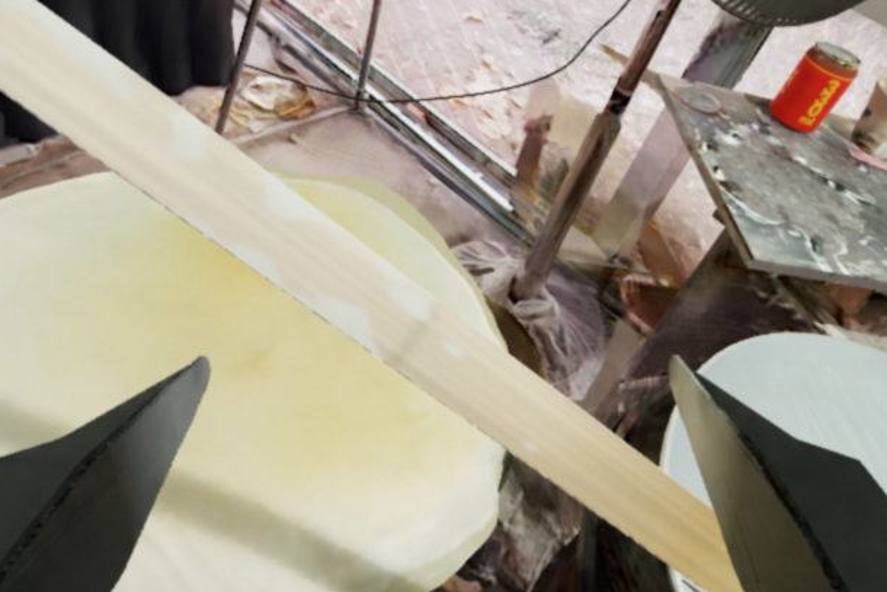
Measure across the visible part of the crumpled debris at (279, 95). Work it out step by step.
True size ~ 22.4 cm
Opposite edges: (248, 83), (316, 110)
Apparent size = sqrt((316 - 248)**2 + (110 - 83)**2) = 73 px
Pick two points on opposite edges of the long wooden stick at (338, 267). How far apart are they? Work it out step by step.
True size ~ 2.6 cm
Opposite edges: (308, 309), (358, 240)
Apparent size = sqrt((358 - 308)**2 + (309 - 240)**2) = 85 px
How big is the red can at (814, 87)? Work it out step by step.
True size ~ 11.6 cm
Opposite edges: (787, 127), (842, 48)
Apparent size = sqrt((842 - 787)**2 + (127 - 48)**2) = 96 px
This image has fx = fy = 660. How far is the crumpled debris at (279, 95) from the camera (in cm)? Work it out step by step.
Depth = focal length * true size / apparent size = 660 * 22.4 / 73 = 202.5 cm
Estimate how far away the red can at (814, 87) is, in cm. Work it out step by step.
Depth = focal length * true size / apparent size = 660 * 11.6 / 96 = 79.8 cm
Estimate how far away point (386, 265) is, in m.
0.207
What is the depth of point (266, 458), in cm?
37.1
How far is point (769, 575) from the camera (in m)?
0.076
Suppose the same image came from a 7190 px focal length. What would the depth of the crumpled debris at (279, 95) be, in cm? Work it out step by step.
Depth = focal length * true size / apparent size = 7190 * 22.4 / 73 = 2206.2 cm
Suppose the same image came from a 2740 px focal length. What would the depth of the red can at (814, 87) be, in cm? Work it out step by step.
Depth = focal length * true size / apparent size = 2740 * 11.6 / 96 = 331.1 cm
